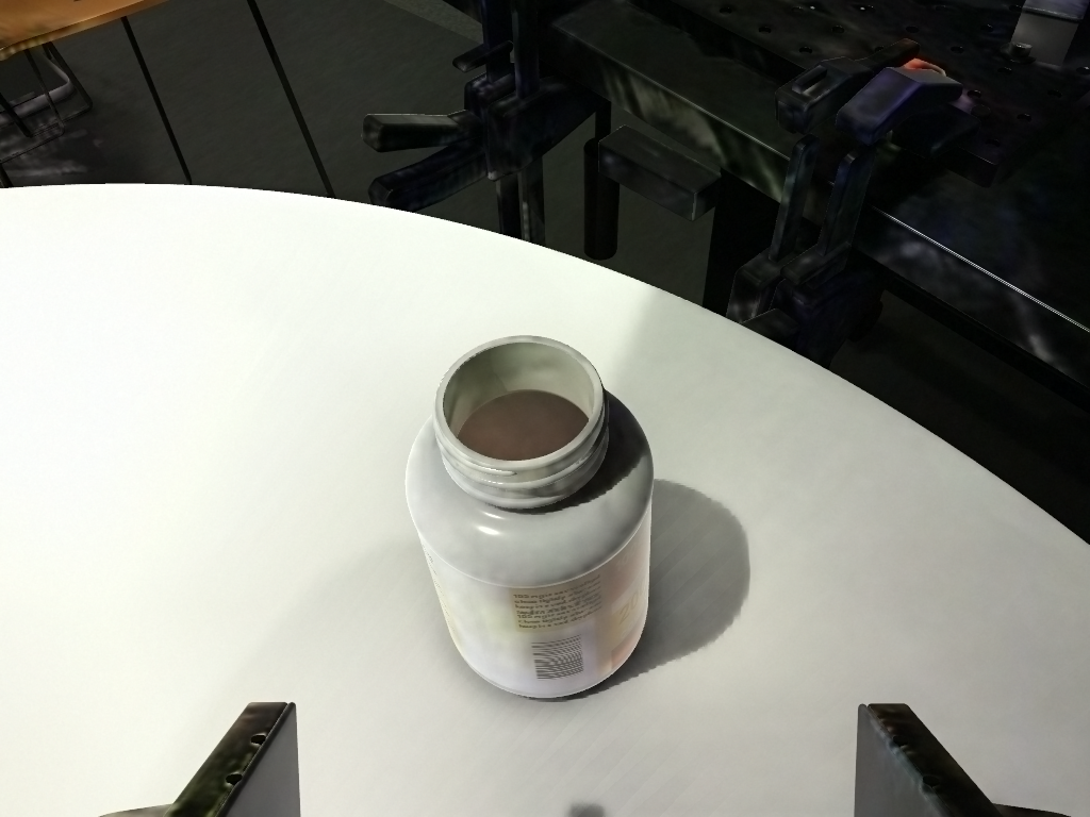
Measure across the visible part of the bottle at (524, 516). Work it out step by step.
Actual size ~ 5.2 cm
Edge pixels: (412, 516), (651, 516)
Size in pixels = 651 - 412 = 239 px
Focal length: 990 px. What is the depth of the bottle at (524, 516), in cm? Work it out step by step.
Distance = focal length * actual size / size in pixels = 990 * 5.2 / 239 = 21.5 cm
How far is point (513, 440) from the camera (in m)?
0.260
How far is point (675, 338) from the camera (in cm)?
33.7
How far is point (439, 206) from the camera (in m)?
1.997
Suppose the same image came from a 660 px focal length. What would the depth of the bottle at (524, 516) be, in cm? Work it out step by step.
Distance = focal length * actual size / size in pixels = 660 * 5.2 / 239 = 14.4 cm
